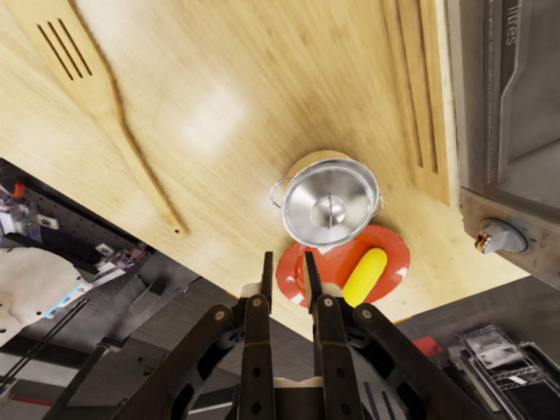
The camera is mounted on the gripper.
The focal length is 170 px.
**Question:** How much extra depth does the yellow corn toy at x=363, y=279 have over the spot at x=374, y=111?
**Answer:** ~107 millimeters.

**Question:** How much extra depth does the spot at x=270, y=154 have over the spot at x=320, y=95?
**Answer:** ~36 millimeters.

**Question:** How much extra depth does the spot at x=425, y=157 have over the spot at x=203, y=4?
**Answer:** ~44 millimeters.

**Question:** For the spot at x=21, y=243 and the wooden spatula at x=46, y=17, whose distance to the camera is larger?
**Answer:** The spot at x=21, y=243.

